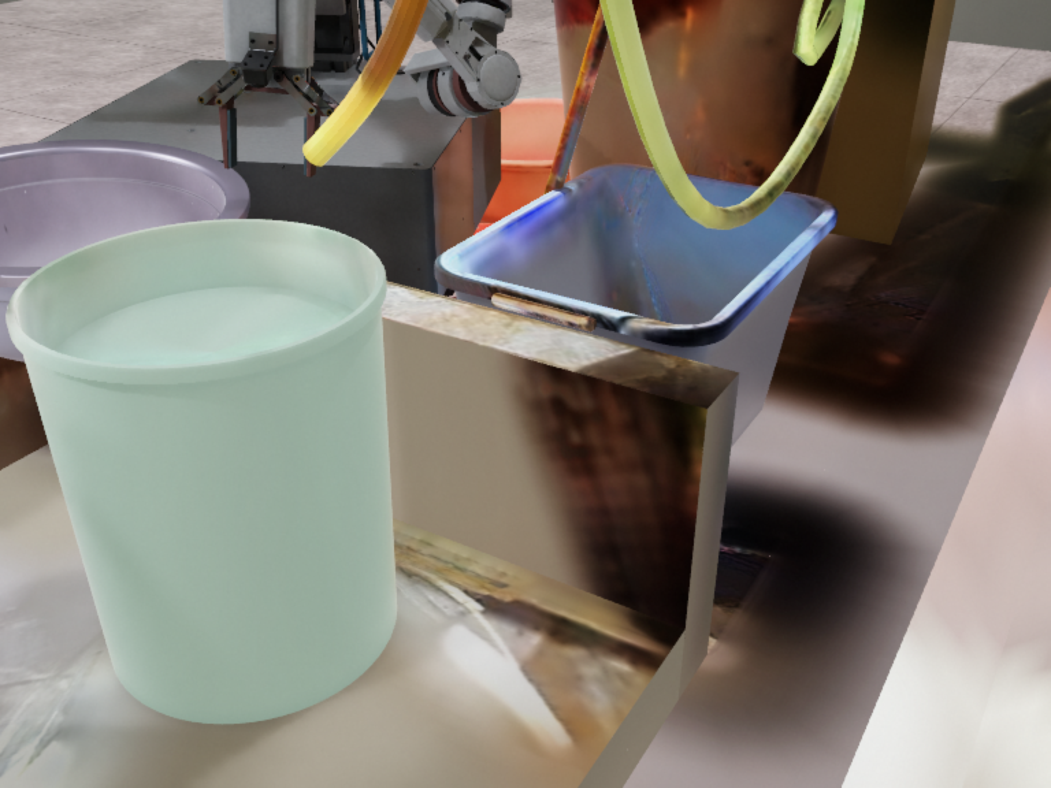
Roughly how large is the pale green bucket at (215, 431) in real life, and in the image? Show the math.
Physical size ≈ 45.8 cm
Edges: (173, 224), (321, 701)
Apparent size = √((321 - 173)² + (701 - 224)²) = 499 px
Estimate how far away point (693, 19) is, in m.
1.517
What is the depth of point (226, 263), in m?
1.018
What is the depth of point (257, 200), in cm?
140.0
